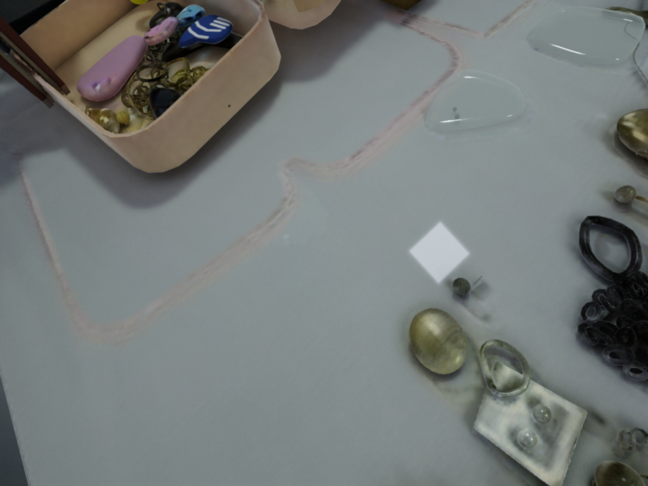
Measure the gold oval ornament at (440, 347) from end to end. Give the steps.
Actual span ≈ 2.3 cm
Edges: (422, 310), (453, 372)
Apparent span = √((453 - 422)² + (372 - 310)²) = 69 px
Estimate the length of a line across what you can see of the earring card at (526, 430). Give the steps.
Actual span ≈ 2.4 cm
Edges: (511, 457), (550, 390)
Apparent span = √((550 - 511)² + (457 - 390)²) = 78 px
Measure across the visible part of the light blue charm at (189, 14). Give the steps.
Actual span ≈ 1.8 cm
Edges: (177, 22), (202, 7)
Apparent span = √((202 - 177)² + (22 - 7)²) = 29 px
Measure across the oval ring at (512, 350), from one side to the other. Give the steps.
Actual span ≈ 1.5 cm
Edges: (483, 374), (527, 359)
Apparent span = √((527 - 483)² + (374 - 359)²) = 46 px
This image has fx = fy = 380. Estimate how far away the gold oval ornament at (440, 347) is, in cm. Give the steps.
Distance = focal length × actual span / apparent span = 380 × 2.3 / 69 = 12.7 cm
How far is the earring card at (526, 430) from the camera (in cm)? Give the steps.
Distance = focal length × actual span / apparent span = 380 × 2.4 / 78 = 11.7 cm
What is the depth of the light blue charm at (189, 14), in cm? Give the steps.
Distance = focal length × actual span / apparent span = 380 × 1.8 / 29 = 23.6 cm
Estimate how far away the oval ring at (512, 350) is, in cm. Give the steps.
Distance = focal length × actual span / apparent span = 380 × 1.5 / 46 = 12.4 cm
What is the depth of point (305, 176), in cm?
18.7
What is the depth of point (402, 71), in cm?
21.2
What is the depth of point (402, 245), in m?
0.157
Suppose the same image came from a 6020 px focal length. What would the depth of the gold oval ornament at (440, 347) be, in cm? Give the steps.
Distance = focal length × actual span / apparent span = 6020 × 2.3 / 69 = 200.7 cm
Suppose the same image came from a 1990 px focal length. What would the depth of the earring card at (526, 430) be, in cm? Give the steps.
Distance = focal length × actual span / apparent span = 1990 × 2.4 / 78 = 61.2 cm
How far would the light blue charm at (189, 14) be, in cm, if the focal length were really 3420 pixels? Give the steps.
Distance = focal length × actual span / apparent span = 3420 × 1.8 / 29 = 212.3 cm
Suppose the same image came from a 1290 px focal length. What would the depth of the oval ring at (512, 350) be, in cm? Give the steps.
Distance = focal length × actual span / apparent span = 1290 × 1.5 / 46 = 42.1 cm
